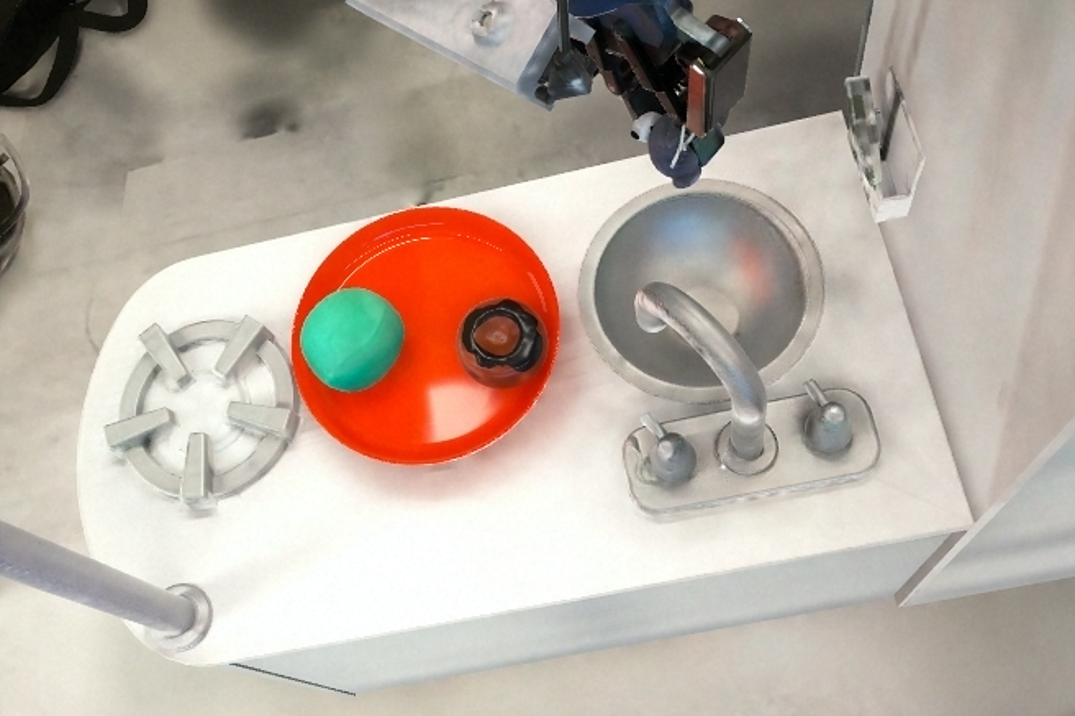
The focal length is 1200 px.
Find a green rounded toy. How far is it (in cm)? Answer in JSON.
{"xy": [343, 336], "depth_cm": 76.0}
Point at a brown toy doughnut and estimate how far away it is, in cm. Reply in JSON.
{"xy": [502, 333], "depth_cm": 77.6}
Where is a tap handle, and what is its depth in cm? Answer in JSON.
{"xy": [830, 418], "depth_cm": 70.8}
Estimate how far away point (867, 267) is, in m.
0.80
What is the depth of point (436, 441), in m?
0.78
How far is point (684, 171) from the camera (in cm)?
63.4
